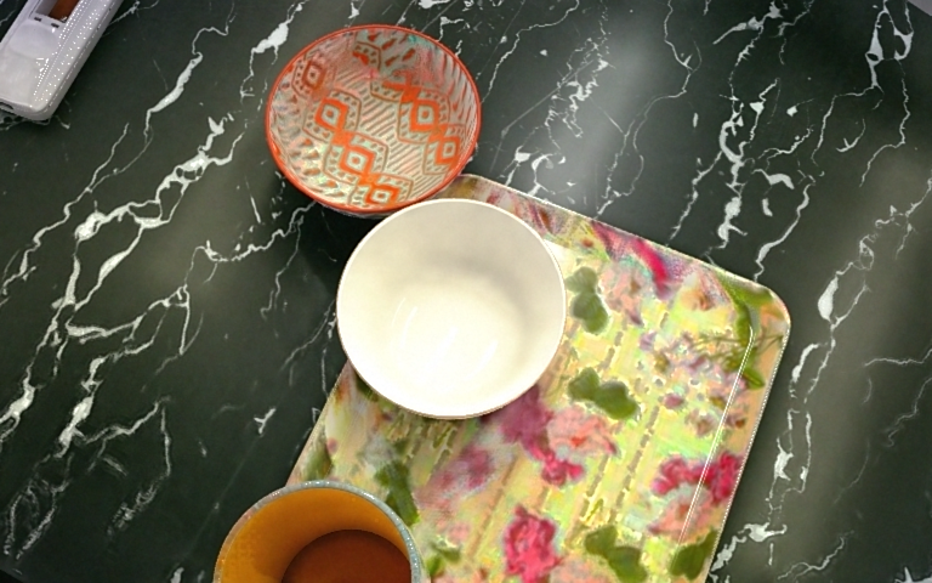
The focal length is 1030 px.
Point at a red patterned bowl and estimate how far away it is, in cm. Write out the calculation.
Pixel: (375, 103)
Edge pixels: (288, 62), (457, 174)
Span in the image = sqrt((457 - 288)^2 + (174 - 62)^2) = 203 px
True span ≈ 11.4 cm
Distance = focal length * true span / span in the image = 1030 * 11.4 / 203 = 57.8 cm
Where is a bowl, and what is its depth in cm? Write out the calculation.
Pixel: (428, 295)
Edge pixels: (336, 308), (567, 308)
Span in the image = 567 - 336 = 231 px
True span ≈ 11.6 cm
Distance = focal length * true span / span in the image = 1030 * 11.6 / 231 = 51.7 cm
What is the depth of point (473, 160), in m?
0.62
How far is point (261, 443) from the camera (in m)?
0.56
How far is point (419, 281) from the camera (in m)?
0.57
